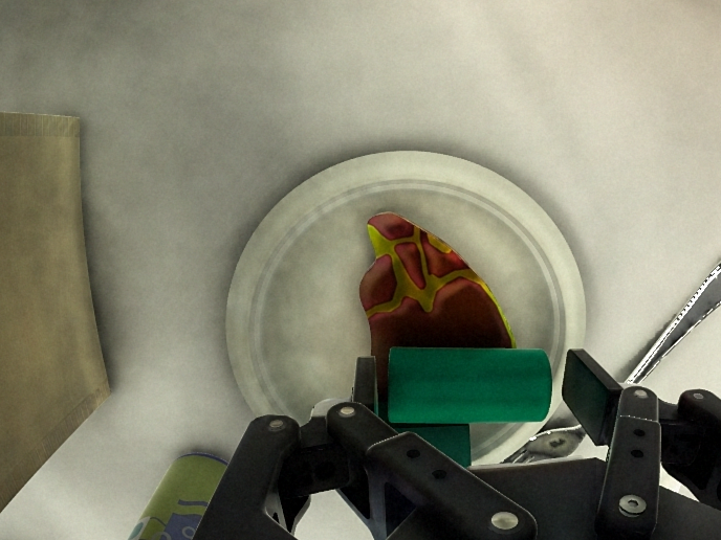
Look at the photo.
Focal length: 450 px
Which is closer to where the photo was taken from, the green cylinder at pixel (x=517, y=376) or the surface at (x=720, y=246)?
The green cylinder at pixel (x=517, y=376) is closest.

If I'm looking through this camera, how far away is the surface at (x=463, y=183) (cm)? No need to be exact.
Roughly 16 cm from the viewpoint.

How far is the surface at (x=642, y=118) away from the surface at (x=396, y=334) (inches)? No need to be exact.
approx 6 in

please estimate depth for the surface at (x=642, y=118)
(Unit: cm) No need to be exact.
17 cm.

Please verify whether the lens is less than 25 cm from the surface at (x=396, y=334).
Yes

